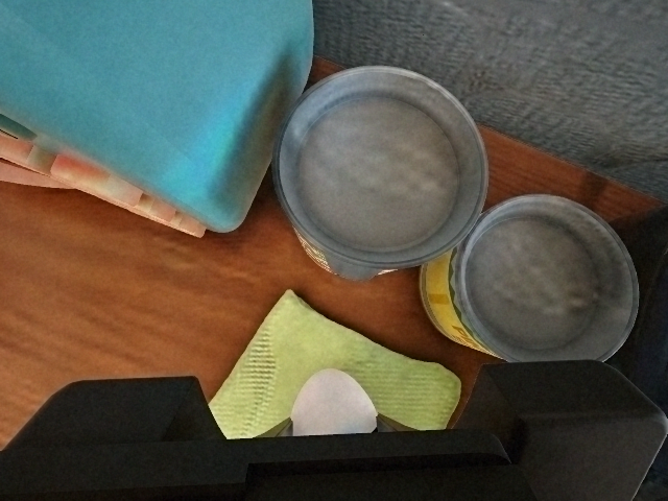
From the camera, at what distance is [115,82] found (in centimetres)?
6.4

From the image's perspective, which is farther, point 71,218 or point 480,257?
point 71,218

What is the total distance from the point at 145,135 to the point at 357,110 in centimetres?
7.2

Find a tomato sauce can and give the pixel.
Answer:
[378,156]

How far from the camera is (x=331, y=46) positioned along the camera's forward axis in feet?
0.655

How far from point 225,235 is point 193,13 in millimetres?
124

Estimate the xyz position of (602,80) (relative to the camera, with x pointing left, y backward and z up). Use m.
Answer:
(-0.118, -0.152, 0.074)

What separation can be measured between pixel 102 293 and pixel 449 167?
0.181m

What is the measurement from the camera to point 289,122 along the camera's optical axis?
11.0cm

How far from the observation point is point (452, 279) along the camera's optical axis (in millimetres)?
138

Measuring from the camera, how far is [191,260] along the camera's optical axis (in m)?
0.186

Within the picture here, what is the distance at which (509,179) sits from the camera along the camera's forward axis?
197 millimetres

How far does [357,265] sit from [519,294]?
7.9 cm

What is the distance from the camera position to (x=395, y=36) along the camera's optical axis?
17.4 cm

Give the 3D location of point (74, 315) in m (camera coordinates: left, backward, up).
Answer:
(0.135, -0.181, -0.034)

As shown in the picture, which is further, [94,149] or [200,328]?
[200,328]

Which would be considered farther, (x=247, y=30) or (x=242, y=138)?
(x=242, y=138)

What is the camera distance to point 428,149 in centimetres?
12.1
